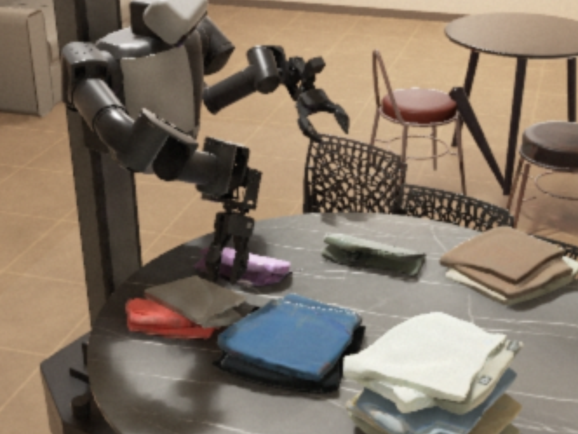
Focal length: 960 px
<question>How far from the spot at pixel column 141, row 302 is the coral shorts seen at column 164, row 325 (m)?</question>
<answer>~0.13 m</answer>
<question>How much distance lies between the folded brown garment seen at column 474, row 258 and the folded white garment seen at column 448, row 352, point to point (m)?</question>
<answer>~0.63 m</answer>
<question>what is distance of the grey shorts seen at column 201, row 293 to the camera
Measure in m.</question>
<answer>~2.27 m</answer>
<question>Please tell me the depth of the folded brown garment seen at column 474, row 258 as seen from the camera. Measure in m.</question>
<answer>~2.46 m</answer>
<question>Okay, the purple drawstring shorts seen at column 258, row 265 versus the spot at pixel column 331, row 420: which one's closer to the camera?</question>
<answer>The spot at pixel column 331, row 420</answer>
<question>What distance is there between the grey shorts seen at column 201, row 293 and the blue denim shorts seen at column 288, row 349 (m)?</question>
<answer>~0.30 m</answer>
